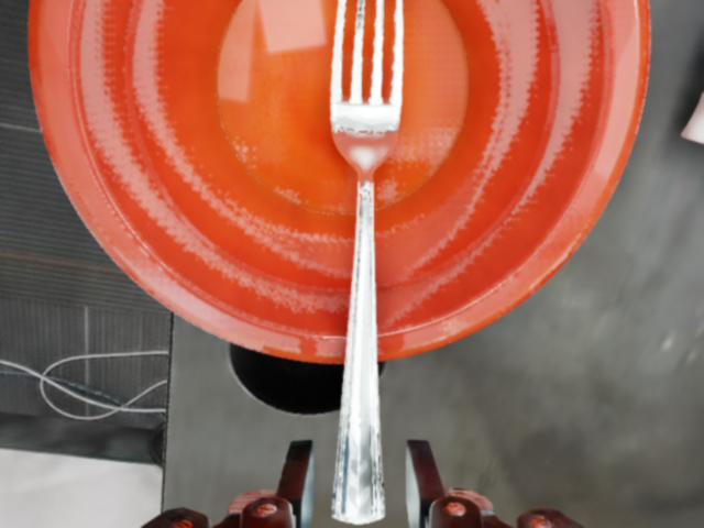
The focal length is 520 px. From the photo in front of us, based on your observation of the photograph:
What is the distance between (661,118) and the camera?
0.204 m

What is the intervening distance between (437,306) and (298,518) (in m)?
0.083

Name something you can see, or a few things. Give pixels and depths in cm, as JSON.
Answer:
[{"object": "silver fork", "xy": [362, 497], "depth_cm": 16.9}]

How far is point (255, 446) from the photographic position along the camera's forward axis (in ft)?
0.864

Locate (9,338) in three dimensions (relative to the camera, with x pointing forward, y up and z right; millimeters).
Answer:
(1080, -154, -712)

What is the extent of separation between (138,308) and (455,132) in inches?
39.15

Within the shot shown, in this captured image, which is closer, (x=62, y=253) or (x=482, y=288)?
(x=482, y=288)

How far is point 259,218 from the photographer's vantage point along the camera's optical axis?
0.199m

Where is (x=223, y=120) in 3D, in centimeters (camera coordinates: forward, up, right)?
(19.7, 5.4, -4.8)

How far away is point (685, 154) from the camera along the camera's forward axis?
210 mm

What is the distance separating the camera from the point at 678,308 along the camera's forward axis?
9.45 inches

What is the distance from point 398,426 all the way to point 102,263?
91.7cm

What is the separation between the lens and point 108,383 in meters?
1.134

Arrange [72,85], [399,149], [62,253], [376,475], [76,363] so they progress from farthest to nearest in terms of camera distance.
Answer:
[76,363] > [62,253] > [399,149] > [376,475] > [72,85]

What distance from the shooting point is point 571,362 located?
0.250 meters

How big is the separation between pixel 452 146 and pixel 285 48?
7.3 centimetres

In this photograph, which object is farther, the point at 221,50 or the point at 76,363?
the point at 76,363

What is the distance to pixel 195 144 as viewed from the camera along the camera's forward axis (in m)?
0.186
